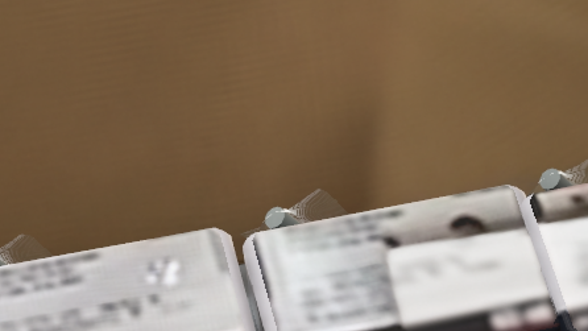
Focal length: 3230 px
The camera sees point (477, 29) at a depth of 63.7 centimeters.
Judging by eye, point (508, 28) is 63.7 centimeters from the camera.
The camera sees point (430, 293) at a depth of 54.2 centimeters.
The vector from point (91, 34) to point (430, 293) has a length of 11.7 centimeters.
